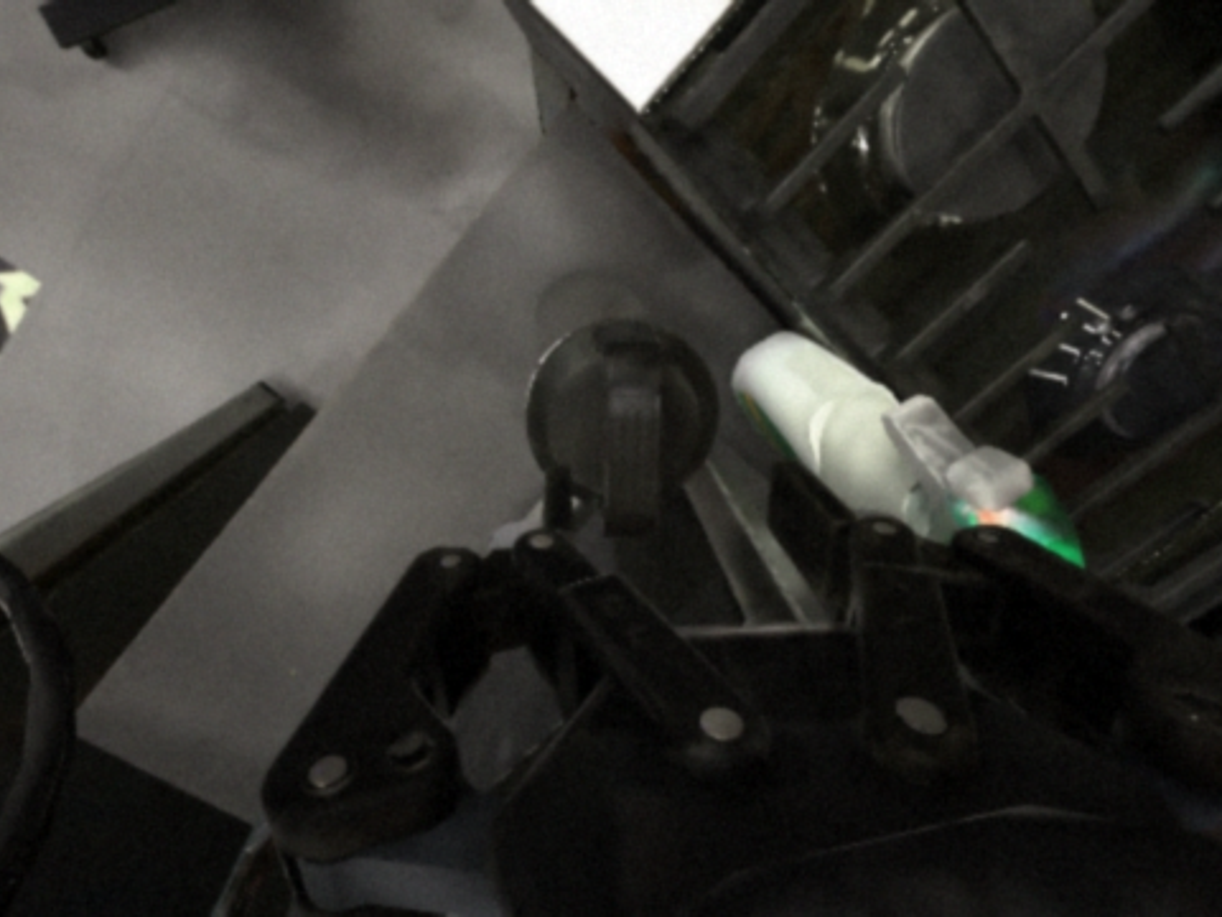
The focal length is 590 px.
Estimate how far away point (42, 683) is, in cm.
10.4
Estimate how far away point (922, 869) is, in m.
0.04
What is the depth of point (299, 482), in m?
0.47
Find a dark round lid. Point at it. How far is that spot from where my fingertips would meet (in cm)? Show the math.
Where the fingertips would meet: pixel (669, 487), depth ≈ 17.3 cm
Dark round lid: pixel (645, 393), depth ≈ 18.5 cm
Forward = object depth − fingertip depth = 18.5 − 17.3 = 1.2 cm
Right of the fingertips ≈ -0.5 cm
Down from the fingertips ≈ -2.9 cm
Total distance = √(forward² + right² + down²) = √(1.2² + (-0.5)² + (-2.9)²) = 3.2 cm
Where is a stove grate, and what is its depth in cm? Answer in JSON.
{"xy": [790, 258], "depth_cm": 33.2}
